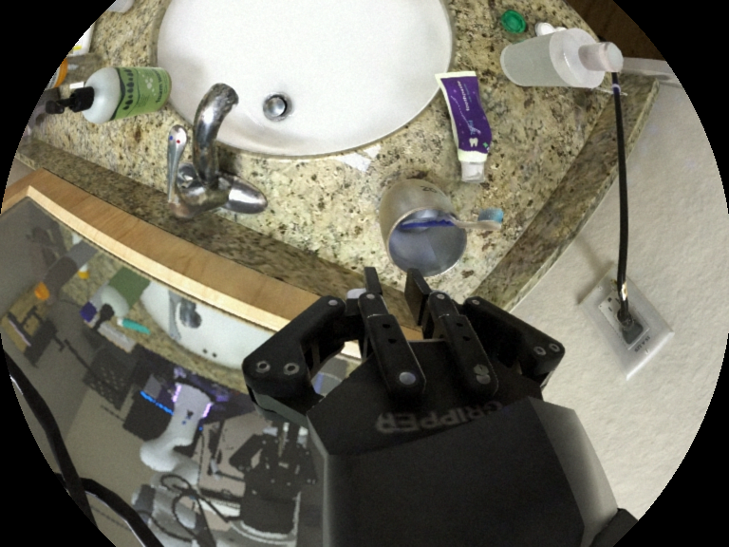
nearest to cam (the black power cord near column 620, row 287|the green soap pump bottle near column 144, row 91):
The black power cord.
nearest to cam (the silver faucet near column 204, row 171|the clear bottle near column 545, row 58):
The clear bottle.
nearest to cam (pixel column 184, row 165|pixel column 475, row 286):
Pixel column 184, row 165.
